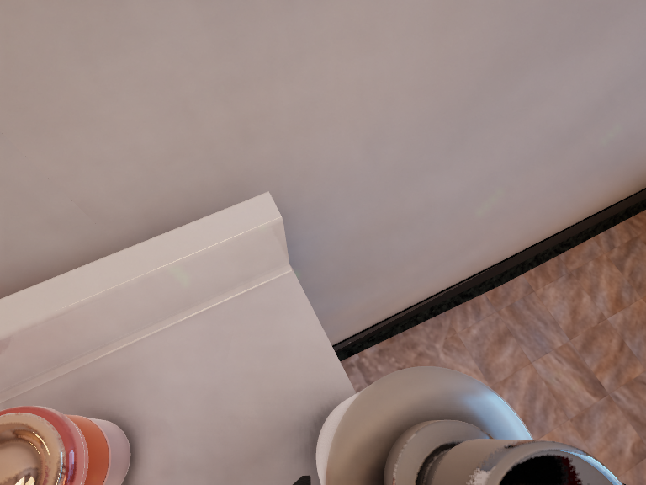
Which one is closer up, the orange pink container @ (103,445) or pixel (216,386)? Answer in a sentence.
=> The orange pink container @ (103,445) is in front.
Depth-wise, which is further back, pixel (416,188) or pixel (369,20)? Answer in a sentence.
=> Pixel (416,188) sits farther back.
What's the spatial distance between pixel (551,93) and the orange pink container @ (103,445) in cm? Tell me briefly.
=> Best guess: 36.2 cm.
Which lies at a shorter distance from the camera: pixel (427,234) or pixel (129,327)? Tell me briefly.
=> Looks like pixel (129,327).
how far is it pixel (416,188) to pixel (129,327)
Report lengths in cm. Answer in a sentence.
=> It's about 24.0 cm.
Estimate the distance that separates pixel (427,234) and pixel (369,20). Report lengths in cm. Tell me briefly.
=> Roughly 35.6 cm.
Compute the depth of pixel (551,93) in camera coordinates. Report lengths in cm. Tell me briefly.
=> 31.1 cm, roughly.
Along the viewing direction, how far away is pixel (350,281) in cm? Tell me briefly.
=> Roughly 51.7 cm.
